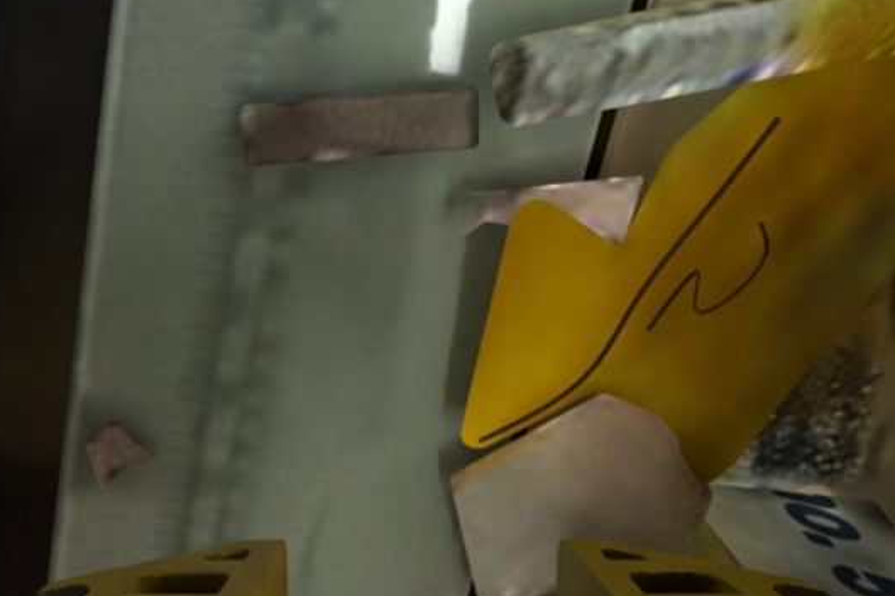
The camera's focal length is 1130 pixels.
[INFO] L/R of the yellow sheet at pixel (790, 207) w.r.t. gripper: right
[INFO] finger-to-small pink scrap gap (mm): 132
[INFO] the spot at pixel (782, 437) side-to-side offset relative to the gripper (mm; use signs: + is left): -100
[INFO] the spot at pixel (821, 38) sideways correction (mm; use signs: + is left): -78
[INFO] the yellow sheet along-axis offset from the gripper tips (mm): 89
